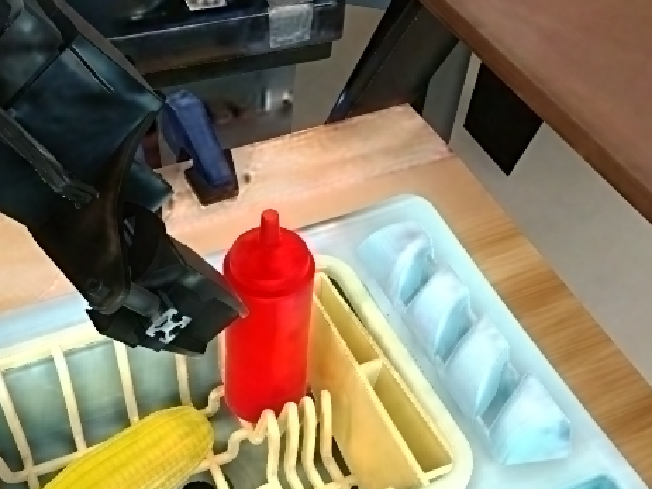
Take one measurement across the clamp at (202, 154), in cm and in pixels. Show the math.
True size ≈ 7.7 cm
Opposite edges: (171, 94), (226, 199)
Apparent size = √((226 - 171)² + (199 - 94)²) = 119 px
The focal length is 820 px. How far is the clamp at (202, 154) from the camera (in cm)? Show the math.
Depth = focal length × true size / apparent size = 820 × 7.7 / 119 = 53.1 cm
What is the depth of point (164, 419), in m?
0.342
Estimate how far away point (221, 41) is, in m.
0.753
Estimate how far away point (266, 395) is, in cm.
33.9
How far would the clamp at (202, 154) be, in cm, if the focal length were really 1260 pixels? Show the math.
Depth = focal length × true size / apparent size = 1260 × 7.7 / 119 = 81.5 cm
